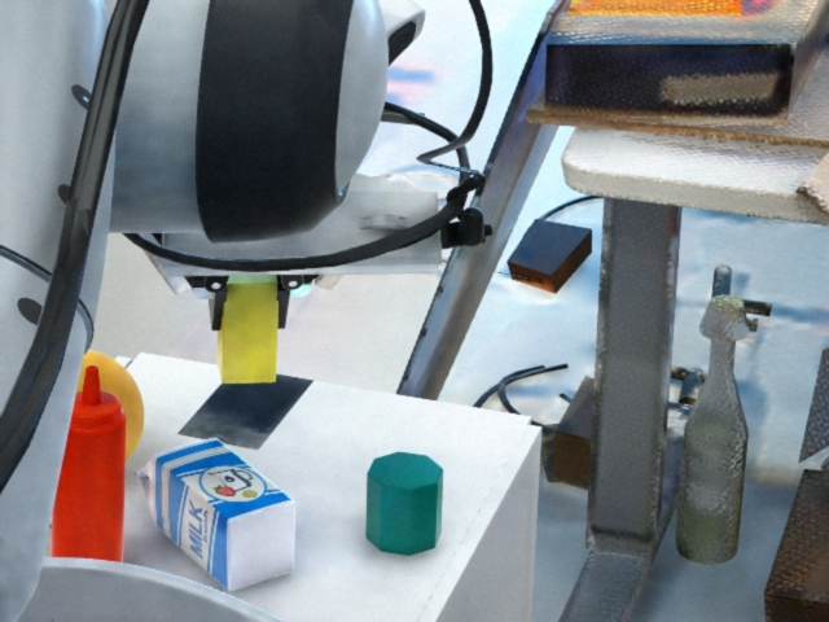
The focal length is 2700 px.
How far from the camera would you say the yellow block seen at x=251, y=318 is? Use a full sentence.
The yellow block seen at x=251, y=318 has a depth from the camera of 1.46 m.
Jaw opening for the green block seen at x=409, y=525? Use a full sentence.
The green block seen at x=409, y=525 has a width of 0.04 m.
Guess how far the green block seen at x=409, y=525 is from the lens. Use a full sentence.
The green block seen at x=409, y=525 sits 1.37 m from the camera.
